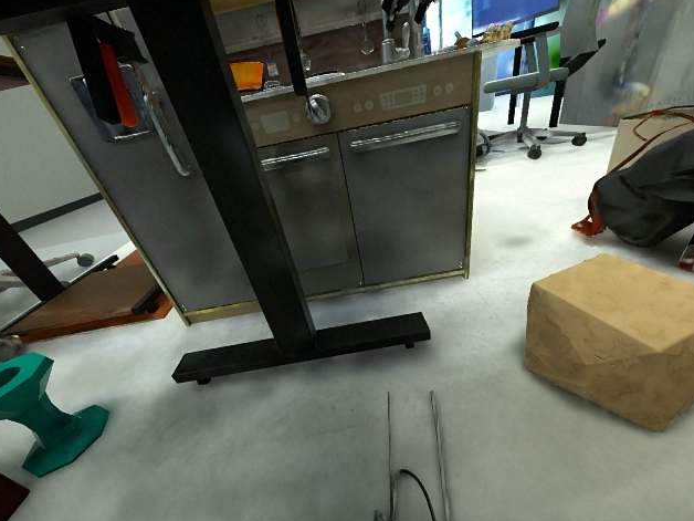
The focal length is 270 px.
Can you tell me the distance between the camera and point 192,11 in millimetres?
305

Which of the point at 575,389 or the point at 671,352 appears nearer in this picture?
the point at 671,352

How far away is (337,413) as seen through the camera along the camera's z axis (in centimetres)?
52.4

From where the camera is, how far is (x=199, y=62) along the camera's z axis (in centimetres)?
32.9

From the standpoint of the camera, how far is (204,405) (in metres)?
0.59

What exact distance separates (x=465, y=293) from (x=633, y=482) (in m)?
0.44

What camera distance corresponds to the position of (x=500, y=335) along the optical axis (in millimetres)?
610

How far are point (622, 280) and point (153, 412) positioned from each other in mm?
960

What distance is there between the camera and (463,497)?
1.264ft

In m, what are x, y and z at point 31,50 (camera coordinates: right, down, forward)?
(-0.603, -0.401, 0.506)

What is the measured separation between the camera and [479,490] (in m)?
0.39

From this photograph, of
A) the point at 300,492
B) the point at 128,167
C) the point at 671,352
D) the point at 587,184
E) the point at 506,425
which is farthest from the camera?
the point at 587,184

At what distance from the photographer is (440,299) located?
750mm

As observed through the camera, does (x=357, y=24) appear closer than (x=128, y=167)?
No

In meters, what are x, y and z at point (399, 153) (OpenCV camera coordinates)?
(0.123, -0.253, 0.627)

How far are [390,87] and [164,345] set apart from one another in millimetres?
918

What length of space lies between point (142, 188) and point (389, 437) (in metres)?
0.76
